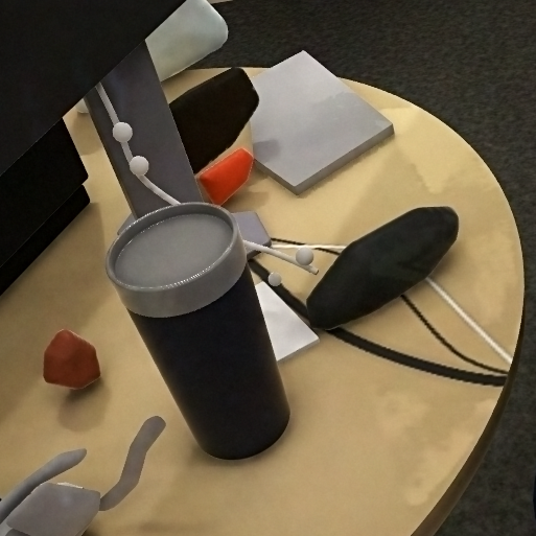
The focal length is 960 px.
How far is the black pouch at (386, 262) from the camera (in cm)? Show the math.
Actual size ≈ 14.6 cm
Endpoints: (307, 310), (458, 219)
Apparent size = √((458 - 307)² + (310 - 219)²) = 176 px
Distance from the camera = focal length × actual size / apparent size = 960 × 14.6 / 176 = 79.6 cm
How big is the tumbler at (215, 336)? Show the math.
Actual size ≈ 19.1 cm
Endpoints: (153, 211), (270, 445)
Apparent size = √((270 - 153)² + (445 - 211)²) = 262 px
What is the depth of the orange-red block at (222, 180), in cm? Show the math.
Actual size ≈ 5.5 cm
Endpoints: (206, 192), (252, 161)
Apparent size = √((252 - 206)² + (192 - 161)²) = 55 px
Distance from the camera = focal length × actual size / apparent size = 960 × 5.5 / 55 = 96.0 cm
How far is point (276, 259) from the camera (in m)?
0.881
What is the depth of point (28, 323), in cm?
89.7
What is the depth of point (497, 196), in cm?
87.3
